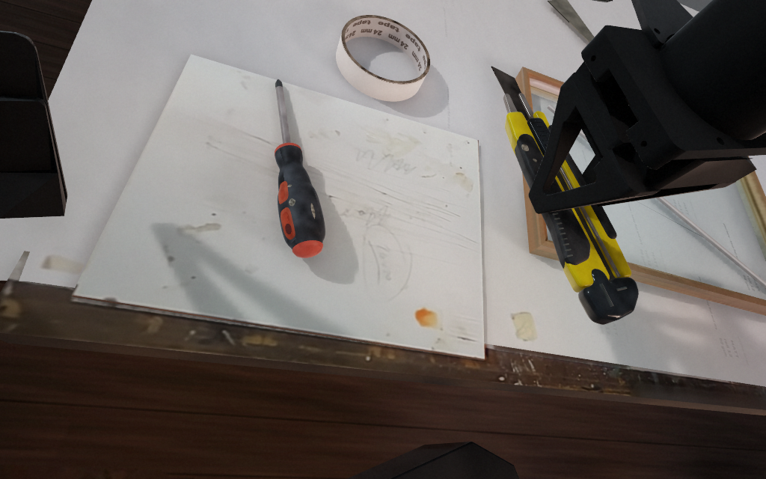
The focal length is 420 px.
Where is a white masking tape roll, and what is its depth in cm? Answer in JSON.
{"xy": [399, 40], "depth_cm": 41.1}
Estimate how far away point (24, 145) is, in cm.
15.9
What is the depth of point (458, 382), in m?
0.30
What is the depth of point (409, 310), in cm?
29.0
